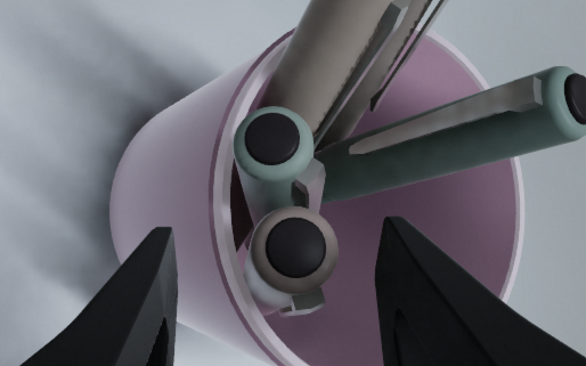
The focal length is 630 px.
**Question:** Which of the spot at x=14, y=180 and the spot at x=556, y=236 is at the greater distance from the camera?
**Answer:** The spot at x=556, y=236

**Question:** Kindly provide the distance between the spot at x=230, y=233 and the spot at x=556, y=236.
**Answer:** 24.7 cm

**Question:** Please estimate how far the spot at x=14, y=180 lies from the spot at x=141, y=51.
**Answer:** 6.2 cm

